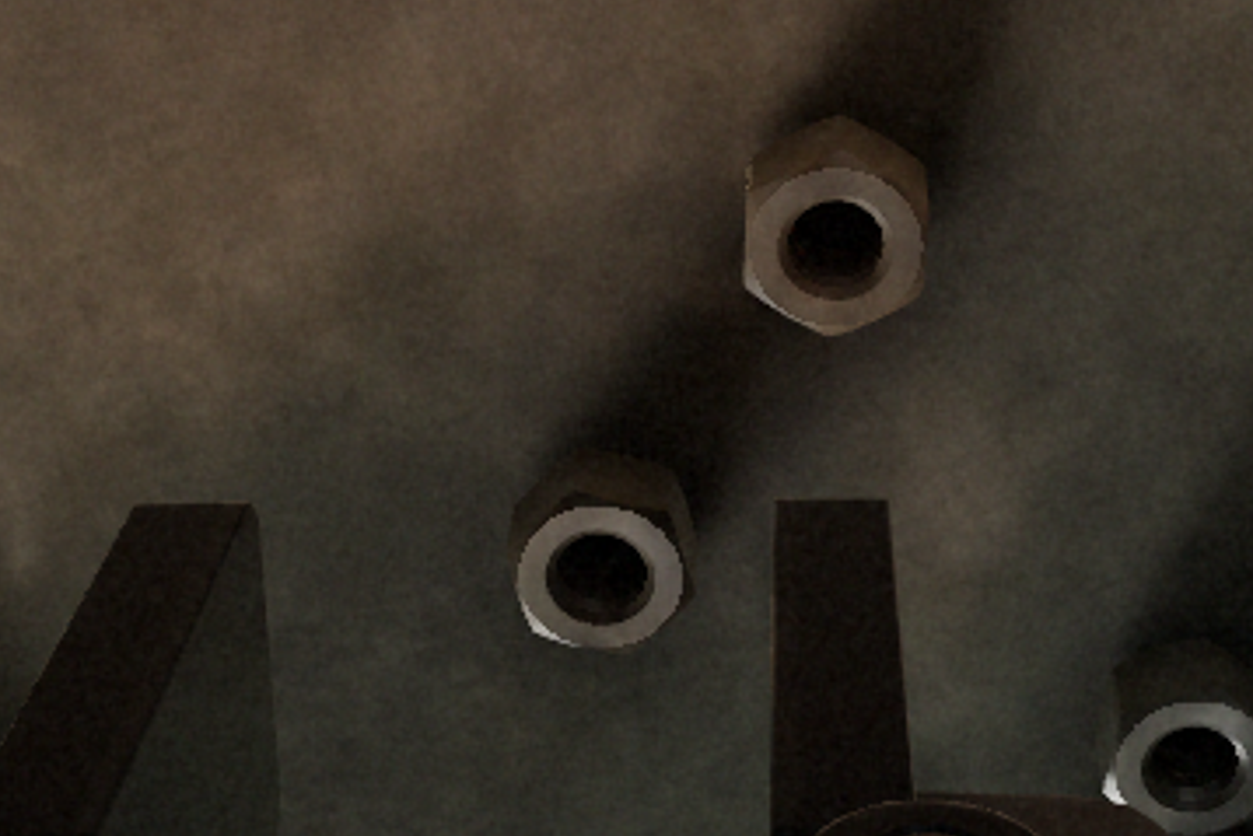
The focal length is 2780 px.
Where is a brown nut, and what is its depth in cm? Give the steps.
Pixel: (897, 201)
Endpoints: (834, 116), (834, 334)
Span in pixels = 334 - 116 = 218 px
True span ~ 1.7 cm
Depth = focal length * true span / span in pixels = 2780 * 1.7 / 218 = 21.7 cm
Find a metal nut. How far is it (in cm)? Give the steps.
Pixel: (1139, 694)
Endpoints: (1173, 644), (1205, 835)
Span in pixels = sqrt((1205 - 1173)**2 + (835 - 644)**2) = 194 px
True span ~ 1.7 cm
Depth = focal length * true span / span in pixels = 2780 * 1.7 / 194 = 24.4 cm
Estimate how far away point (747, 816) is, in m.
0.252
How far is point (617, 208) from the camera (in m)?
0.228
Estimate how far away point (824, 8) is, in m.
0.221
